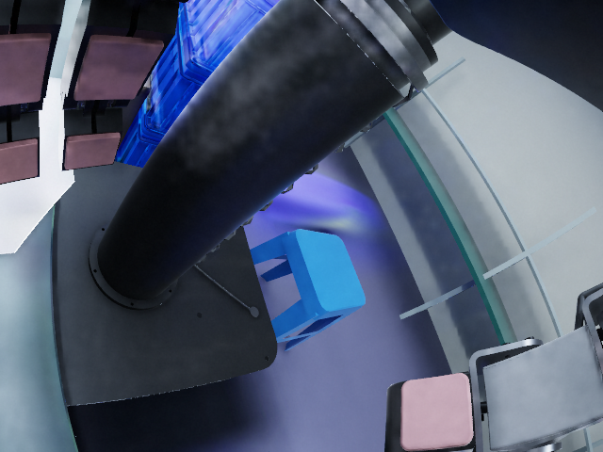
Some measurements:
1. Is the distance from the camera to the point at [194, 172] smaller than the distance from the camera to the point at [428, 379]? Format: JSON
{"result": false}
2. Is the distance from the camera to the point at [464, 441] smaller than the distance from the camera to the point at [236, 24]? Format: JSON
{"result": true}
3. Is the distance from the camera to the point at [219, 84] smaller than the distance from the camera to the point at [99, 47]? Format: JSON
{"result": false}
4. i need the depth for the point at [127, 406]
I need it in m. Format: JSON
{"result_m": 0.710}
